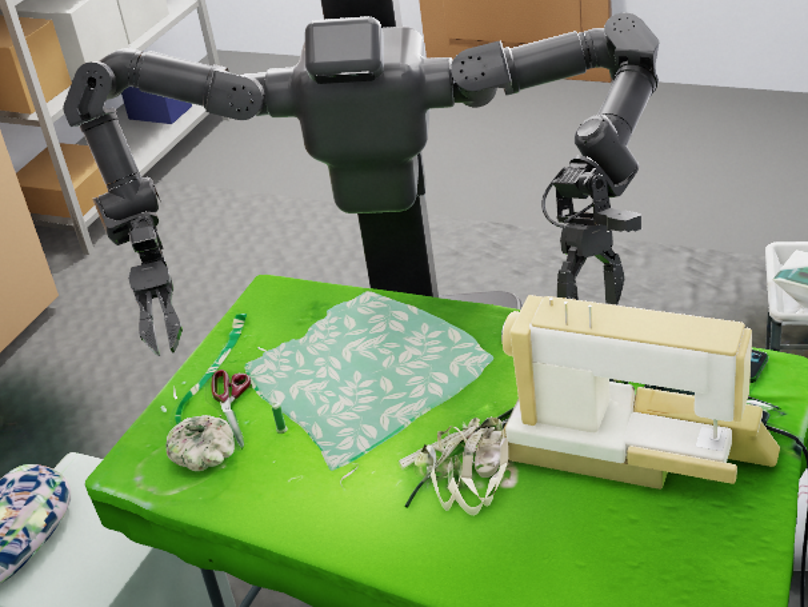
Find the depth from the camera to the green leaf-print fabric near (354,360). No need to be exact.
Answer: 2.5 metres.
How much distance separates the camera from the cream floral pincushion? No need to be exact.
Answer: 2.3 metres.
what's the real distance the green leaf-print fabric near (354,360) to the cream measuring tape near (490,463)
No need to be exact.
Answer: 0.4 metres.
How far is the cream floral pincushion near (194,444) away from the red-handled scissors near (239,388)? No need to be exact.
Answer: 0.2 metres.
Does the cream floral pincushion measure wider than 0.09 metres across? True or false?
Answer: True.
